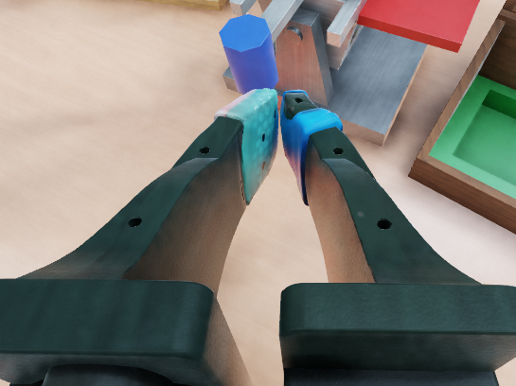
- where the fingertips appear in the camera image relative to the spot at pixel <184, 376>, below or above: above
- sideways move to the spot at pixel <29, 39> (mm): 181 to the left
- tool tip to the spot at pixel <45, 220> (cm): 14.9
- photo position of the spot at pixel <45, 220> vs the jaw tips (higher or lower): lower
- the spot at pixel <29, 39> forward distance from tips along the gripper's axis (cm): 13.8
